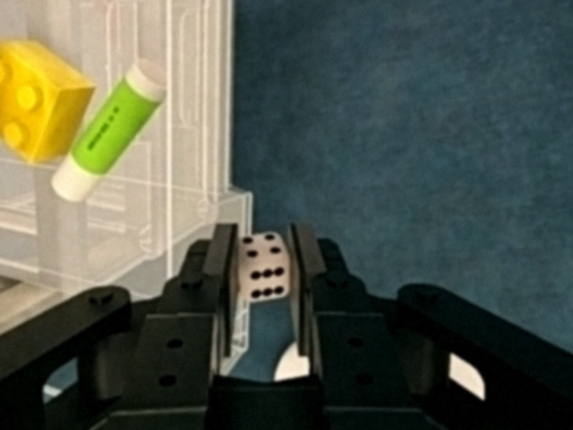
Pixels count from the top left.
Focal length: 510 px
[request] Distance of the white die at (273, 256) from the lens (inches)?
[reply] 6.1
[request] Estimate the camera's range to pixel (280, 371). Give it in inches.
[reply] 14.1
[request] I'd like the distance from the camera to pixel (124, 406). Give it in inches.
[reply] 2.8
